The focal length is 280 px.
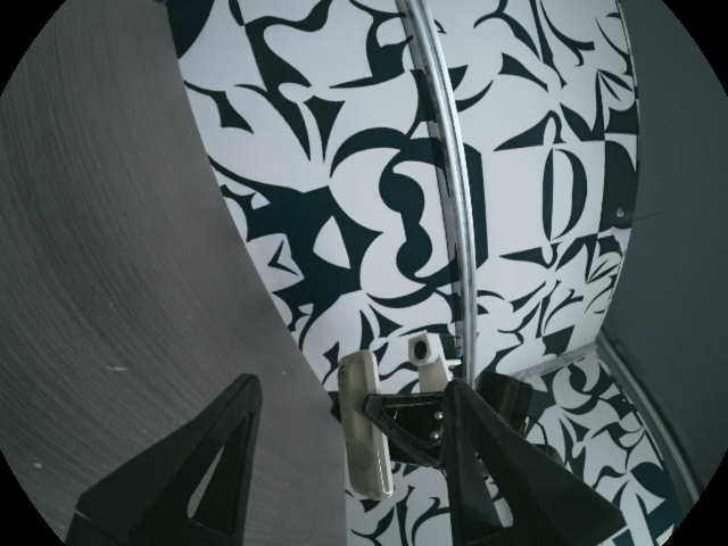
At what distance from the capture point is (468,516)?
0.065 metres

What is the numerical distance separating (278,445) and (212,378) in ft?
0.608

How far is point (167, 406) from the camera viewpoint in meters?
0.206

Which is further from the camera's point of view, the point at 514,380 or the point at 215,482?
the point at 514,380

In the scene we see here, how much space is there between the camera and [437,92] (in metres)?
0.360

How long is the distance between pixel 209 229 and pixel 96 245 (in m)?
0.207

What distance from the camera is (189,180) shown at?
327mm

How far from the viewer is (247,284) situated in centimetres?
45.1

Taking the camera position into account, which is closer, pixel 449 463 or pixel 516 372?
pixel 449 463

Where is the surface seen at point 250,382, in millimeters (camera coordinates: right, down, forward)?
(-41, 40, 90)

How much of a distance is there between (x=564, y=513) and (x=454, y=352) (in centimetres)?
26.8

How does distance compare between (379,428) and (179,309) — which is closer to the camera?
(379,428)

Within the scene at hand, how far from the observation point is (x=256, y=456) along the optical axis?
31.6 centimetres

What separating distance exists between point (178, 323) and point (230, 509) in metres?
0.256

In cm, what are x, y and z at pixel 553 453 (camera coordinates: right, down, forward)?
(20.8, 19.8, 21.1)

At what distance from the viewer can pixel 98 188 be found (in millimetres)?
168

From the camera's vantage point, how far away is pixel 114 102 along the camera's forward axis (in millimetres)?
176
